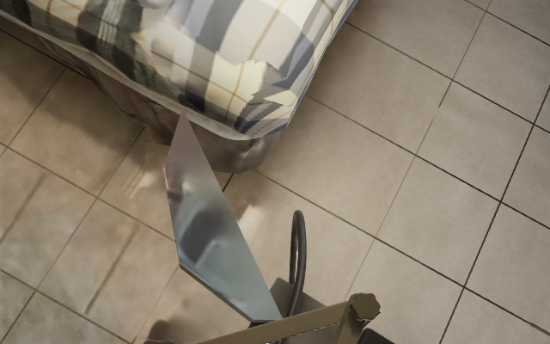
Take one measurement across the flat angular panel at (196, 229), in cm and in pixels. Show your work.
Real size ≈ 11.1 cm
Edge pixels: (175, 240), (232, 213)
Apparent size = √((232 − 175)² + (240 − 213)²) = 63 px
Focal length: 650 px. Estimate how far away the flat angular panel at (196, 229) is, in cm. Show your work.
Distance = focal length × real size / apparent size = 650 × 11.1 / 63 = 114.5 cm
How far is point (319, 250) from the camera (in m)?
2.007
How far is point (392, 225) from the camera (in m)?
2.060
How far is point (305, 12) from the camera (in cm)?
141.3
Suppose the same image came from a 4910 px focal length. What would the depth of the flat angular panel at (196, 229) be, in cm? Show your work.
Distance = focal length × real size / apparent size = 4910 × 11.1 / 63 = 865.1 cm
